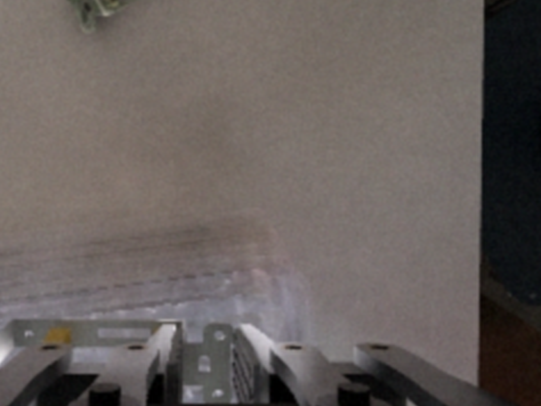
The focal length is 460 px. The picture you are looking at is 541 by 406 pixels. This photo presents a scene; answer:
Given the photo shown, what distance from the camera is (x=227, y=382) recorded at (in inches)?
6.13

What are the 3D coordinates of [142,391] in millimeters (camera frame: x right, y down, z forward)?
(-22, 30, 71)

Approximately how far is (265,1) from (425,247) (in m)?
0.225

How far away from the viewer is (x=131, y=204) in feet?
1.117

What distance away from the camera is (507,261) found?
37.53 inches

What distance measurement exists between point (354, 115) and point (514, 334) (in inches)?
31.70

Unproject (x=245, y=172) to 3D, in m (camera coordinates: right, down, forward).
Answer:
(-0.026, -0.024, 0.352)

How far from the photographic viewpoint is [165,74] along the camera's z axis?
0.327 m

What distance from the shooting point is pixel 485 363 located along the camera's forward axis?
2.909 ft

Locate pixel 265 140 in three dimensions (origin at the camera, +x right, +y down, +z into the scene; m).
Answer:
(-0.010, -0.048, 0.350)

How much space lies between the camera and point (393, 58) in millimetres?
355

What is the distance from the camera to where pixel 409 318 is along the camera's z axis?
399 mm

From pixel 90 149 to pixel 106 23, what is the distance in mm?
91

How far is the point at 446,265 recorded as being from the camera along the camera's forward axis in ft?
1.296

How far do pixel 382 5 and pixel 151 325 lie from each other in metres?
0.285

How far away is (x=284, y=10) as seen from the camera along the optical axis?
0.335 meters
